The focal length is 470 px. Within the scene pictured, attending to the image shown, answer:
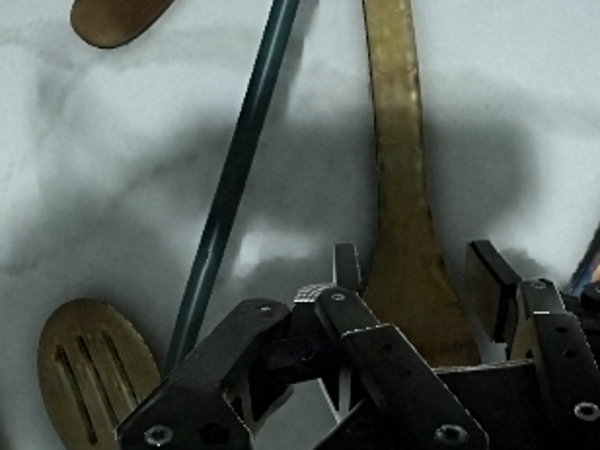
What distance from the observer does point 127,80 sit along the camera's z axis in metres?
0.22

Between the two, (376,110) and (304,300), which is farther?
(376,110)

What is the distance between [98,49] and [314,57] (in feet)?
0.39

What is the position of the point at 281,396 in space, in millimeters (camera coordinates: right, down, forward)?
(-5, 44, 116)

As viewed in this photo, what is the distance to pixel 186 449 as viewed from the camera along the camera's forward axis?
0.229 feet

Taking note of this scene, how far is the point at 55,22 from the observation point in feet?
0.75

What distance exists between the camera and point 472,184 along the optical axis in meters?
0.19

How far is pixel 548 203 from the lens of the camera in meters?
0.19

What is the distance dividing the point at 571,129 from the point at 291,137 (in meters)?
0.13

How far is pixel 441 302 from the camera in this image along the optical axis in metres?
0.18

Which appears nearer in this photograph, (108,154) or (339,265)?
(339,265)

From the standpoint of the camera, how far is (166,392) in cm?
8.4

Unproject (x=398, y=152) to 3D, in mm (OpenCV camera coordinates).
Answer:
(41, -29, 188)

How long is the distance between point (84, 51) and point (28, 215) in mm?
92

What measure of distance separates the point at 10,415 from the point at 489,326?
22.5cm

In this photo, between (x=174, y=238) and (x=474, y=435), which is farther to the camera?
(x=174, y=238)

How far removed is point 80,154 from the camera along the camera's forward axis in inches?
8.38
